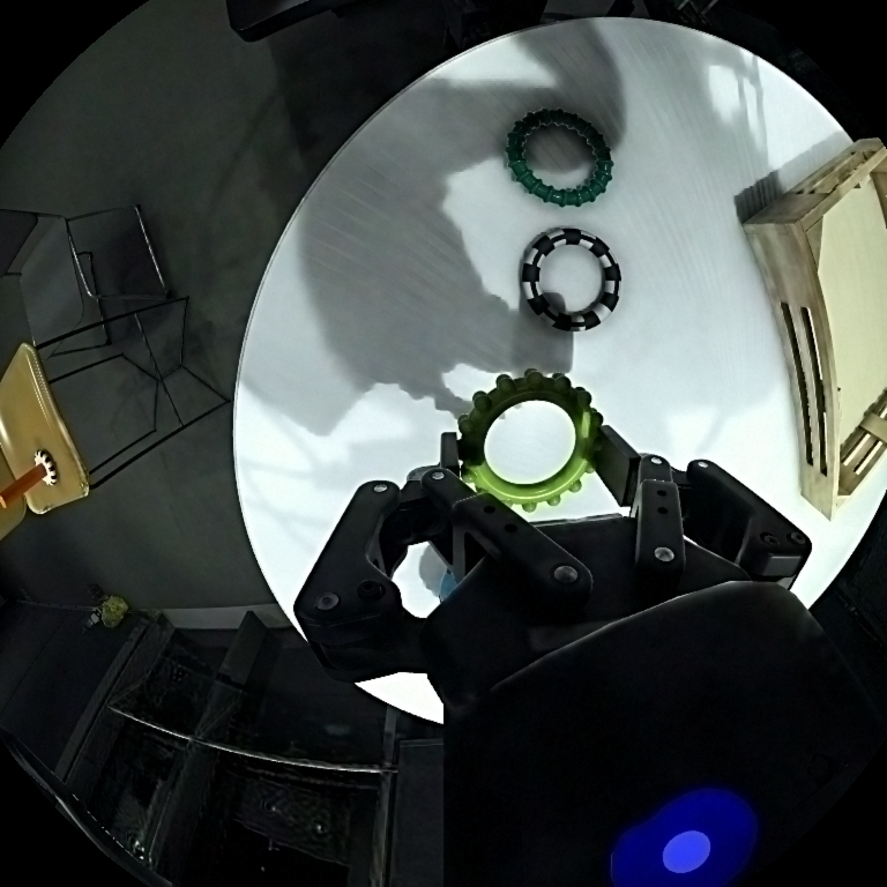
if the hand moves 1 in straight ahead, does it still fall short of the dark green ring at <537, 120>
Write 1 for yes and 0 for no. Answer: 1
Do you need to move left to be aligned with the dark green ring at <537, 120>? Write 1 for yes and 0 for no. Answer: 0
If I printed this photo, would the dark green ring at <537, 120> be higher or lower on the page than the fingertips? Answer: Higher
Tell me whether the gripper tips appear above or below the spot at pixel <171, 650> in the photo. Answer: Above
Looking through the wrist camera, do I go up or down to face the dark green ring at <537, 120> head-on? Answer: Up
